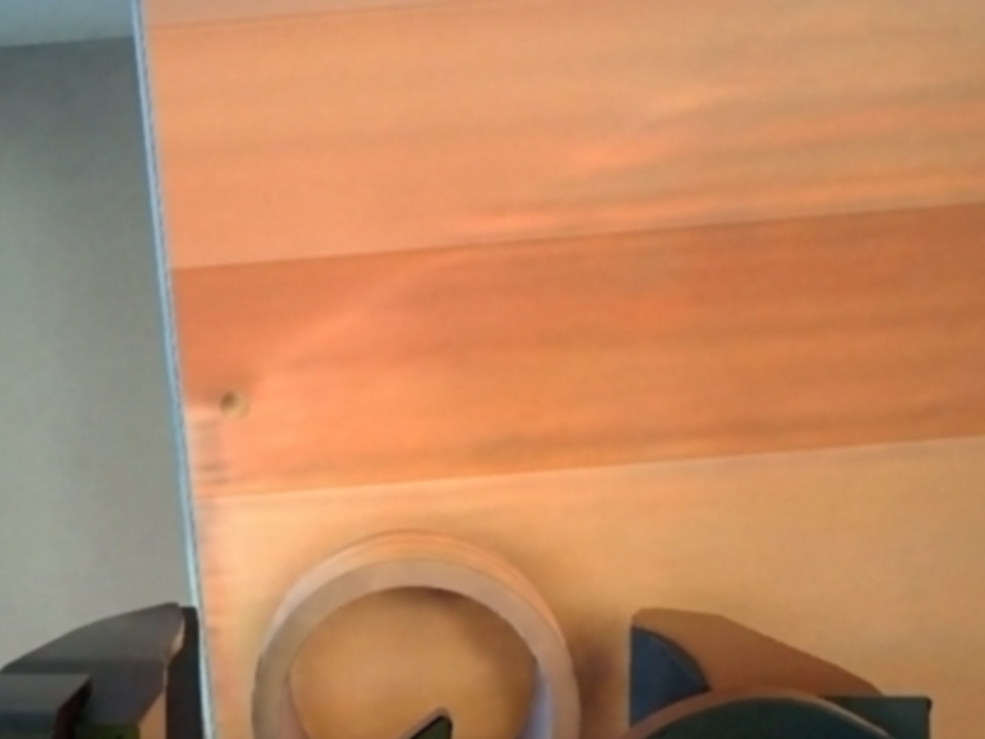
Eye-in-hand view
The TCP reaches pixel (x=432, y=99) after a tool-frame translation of 0.3 centimeters to the right, 7.5 centimeters up and 0.6 centimeters forward.
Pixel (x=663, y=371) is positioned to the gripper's right.
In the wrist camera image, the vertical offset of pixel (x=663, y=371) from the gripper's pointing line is 4.1 centimeters up.
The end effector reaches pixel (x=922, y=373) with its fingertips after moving 6.6 centimeters to the right, 4.0 centimeters up and 0.9 centimeters forward.
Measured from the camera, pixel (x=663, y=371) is 16.7 centimeters away.
